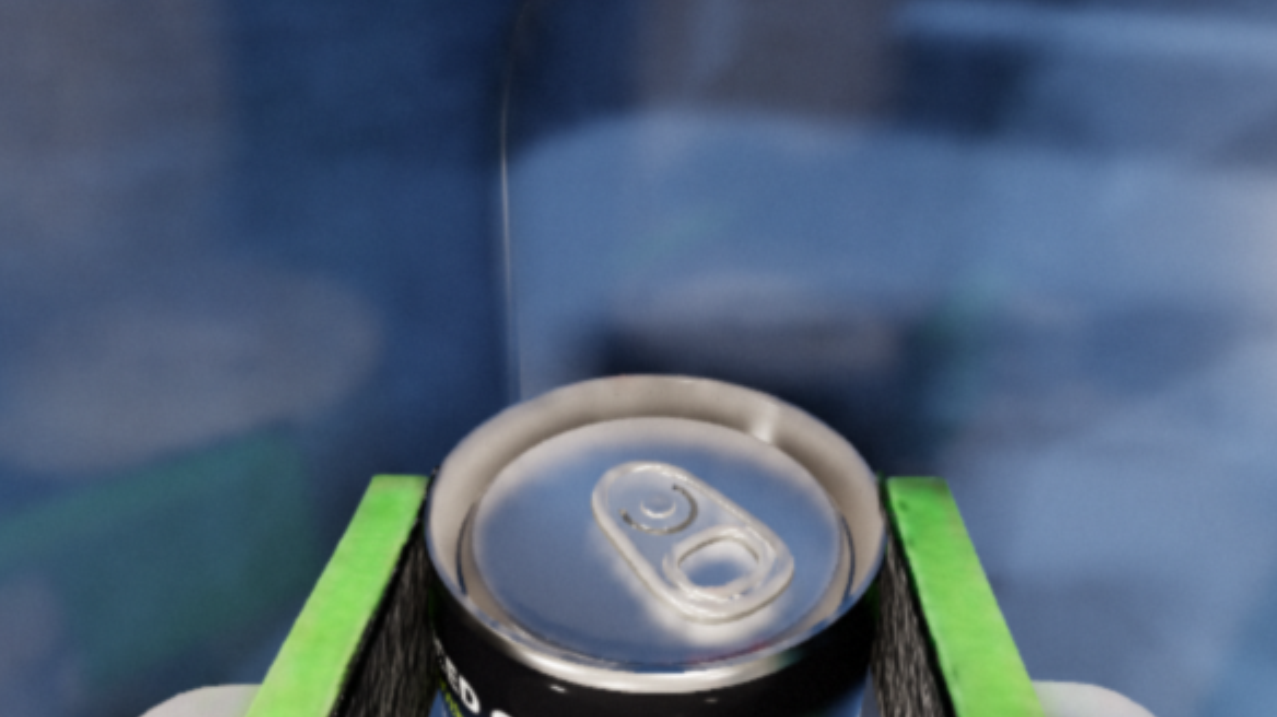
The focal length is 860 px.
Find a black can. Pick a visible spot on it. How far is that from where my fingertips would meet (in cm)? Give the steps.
Where the fingertips would meet: pixel (658, 529), depth ≈ 10.7 cm
Black can: pixel (718, 600), depth ≈ 8.7 cm
Ahead = object depth - fingertip depth = 8.7 - 10.7 = -2.0 cm
Right of the fingertips ≈ 0.7 cm
Down from the fingertips ≈ 0.2 cm
Straight-line distance = √(ahead² + right² + down²) = √((-2.0)² + 0.7² + 0.2²) = 2.1 cm
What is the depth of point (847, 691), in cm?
8.9
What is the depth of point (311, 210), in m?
0.09
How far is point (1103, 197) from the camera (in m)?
0.10
